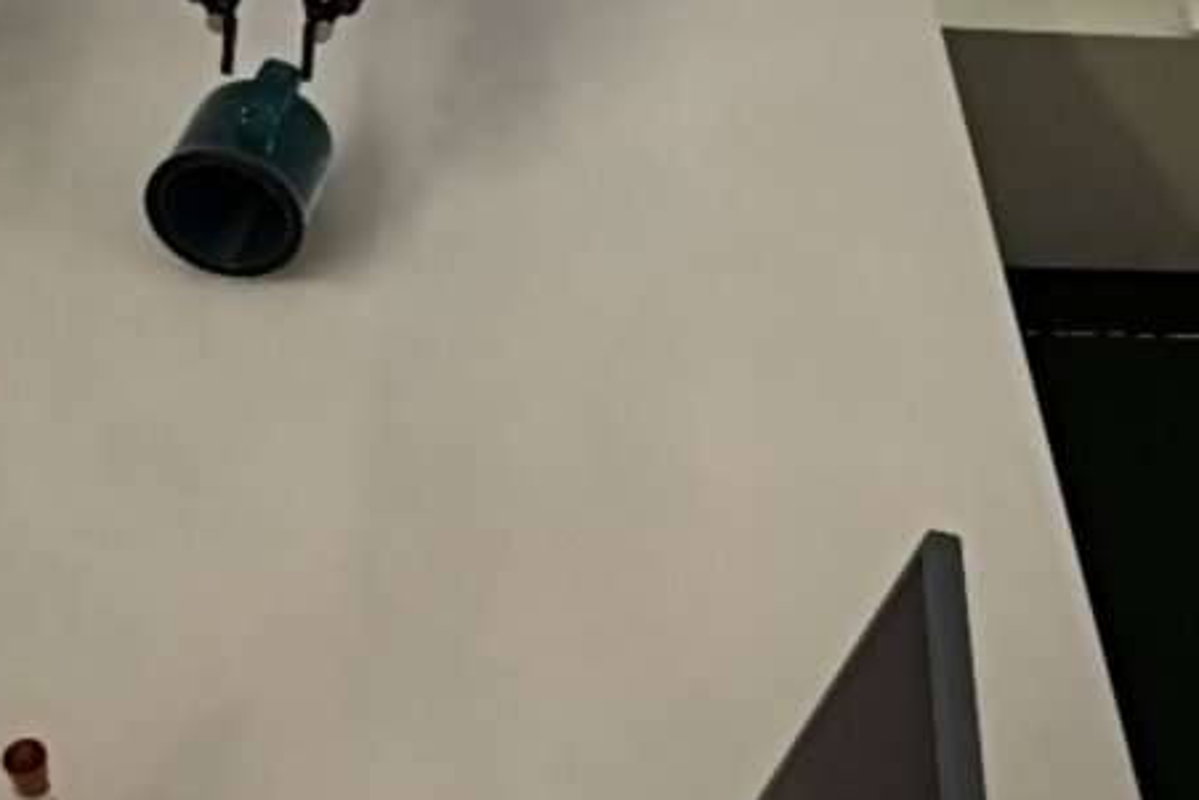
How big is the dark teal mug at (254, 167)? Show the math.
Actual size ≈ 13.0 cm
Endpoints: (190, 262), (303, 98)
Apparent size = √((303 - 190)² + (262 - 98)²) = 199 px
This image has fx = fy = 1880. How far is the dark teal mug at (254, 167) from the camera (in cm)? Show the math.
Depth = focal length × actual size / apparent size = 1880 × 13.0 / 199 = 122.8 cm
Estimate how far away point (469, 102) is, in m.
1.412
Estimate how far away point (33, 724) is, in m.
0.986
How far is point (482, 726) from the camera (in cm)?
101.5
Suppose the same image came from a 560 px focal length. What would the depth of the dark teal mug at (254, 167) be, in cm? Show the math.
Depth = focal length × actual size / apparent size = 560 × 13.0 / 199 = 36.6 cm
